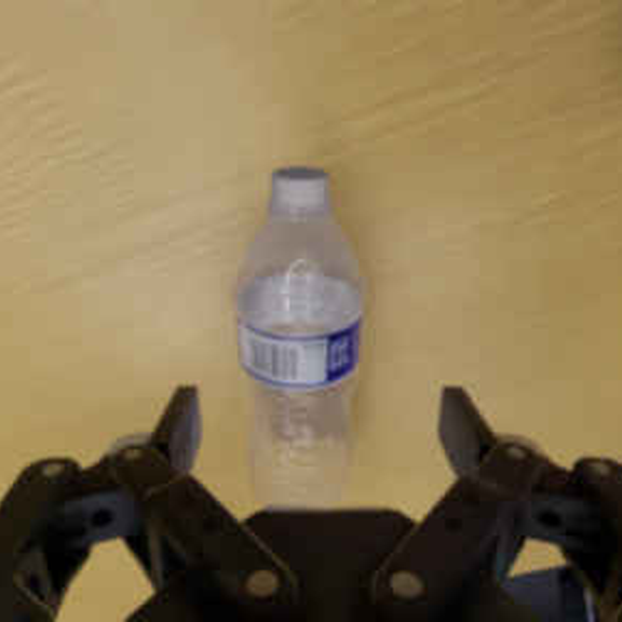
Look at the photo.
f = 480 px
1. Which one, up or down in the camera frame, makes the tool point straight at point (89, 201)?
up
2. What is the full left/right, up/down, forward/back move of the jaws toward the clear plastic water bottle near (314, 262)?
0.2 cm left; 4.0 cm up; 4.1 cm forward
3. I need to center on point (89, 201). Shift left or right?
left
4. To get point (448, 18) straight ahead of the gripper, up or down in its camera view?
up
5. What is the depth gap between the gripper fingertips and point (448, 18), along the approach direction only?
8.0 cm
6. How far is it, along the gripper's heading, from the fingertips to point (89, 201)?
9.2 cm
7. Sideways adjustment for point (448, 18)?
5.8 cm right
